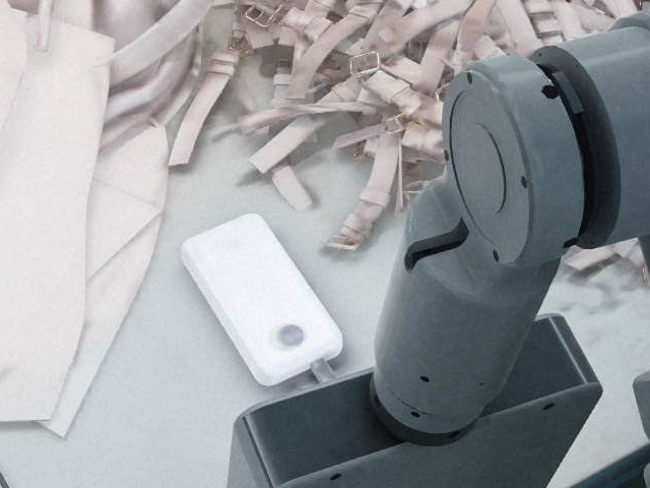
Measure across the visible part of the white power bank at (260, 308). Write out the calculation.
Actual size ≈ 7.3 cm
Endpoints: (225, 331), (305, 281)
Size in the image = √((305 - 225)² + (331 - 281)²) = 94 px
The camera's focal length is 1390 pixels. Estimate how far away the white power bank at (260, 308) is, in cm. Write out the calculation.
Depth = focal length × actual size / size in the image = 1390 × 7.3 / 94 = 107.9 cm
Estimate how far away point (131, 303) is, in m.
1.09
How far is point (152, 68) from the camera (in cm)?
123.3
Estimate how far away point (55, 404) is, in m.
1.02
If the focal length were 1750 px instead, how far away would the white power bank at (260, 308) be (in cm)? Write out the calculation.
Depth = focal length × actual size / size in the image = 1750 × 7.3 / 94 = 135.9 cm
